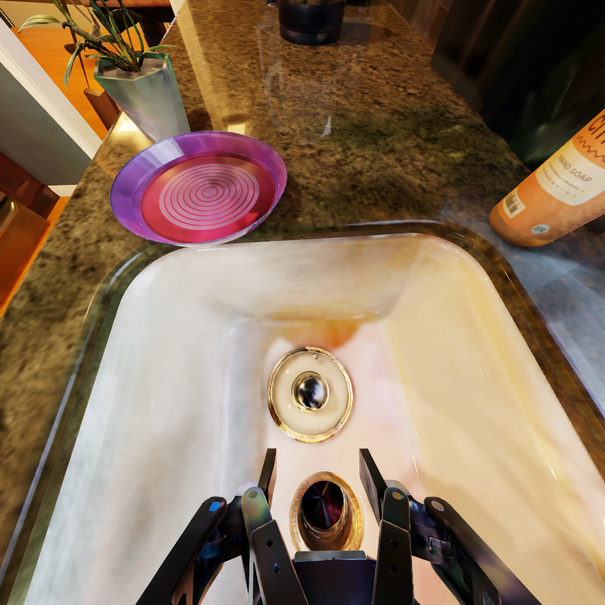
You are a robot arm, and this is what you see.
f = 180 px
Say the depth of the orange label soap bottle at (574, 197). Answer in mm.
150 millimetres

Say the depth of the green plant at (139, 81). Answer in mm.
196 millimetres

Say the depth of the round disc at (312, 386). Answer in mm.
294 millimetres

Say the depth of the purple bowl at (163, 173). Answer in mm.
230 millimetres

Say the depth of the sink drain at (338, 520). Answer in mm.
313 millimetres

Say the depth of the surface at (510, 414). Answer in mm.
183 millimetres

